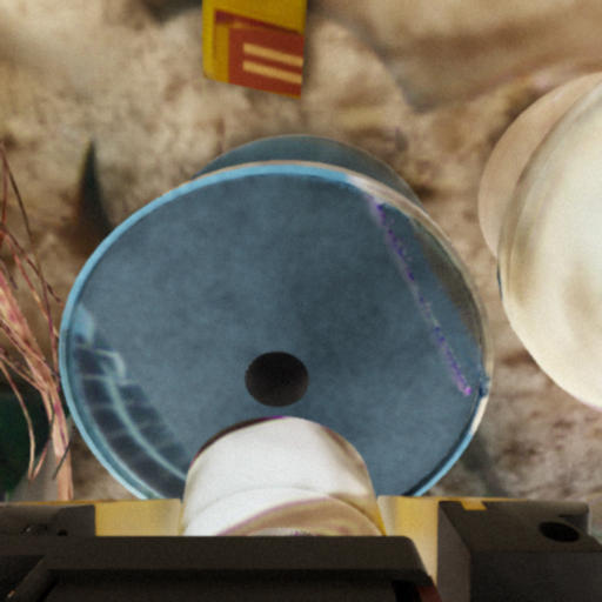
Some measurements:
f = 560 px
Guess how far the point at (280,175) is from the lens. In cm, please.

14.6 cm from the camera.

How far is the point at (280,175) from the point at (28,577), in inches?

Estimated: 4.2 in.

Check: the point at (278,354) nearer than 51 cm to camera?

Yes.

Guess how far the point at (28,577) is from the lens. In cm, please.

Estimated at 6.5 cm.

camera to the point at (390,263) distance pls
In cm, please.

Close to 15.6 cm.

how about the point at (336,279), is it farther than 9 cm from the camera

Yes.

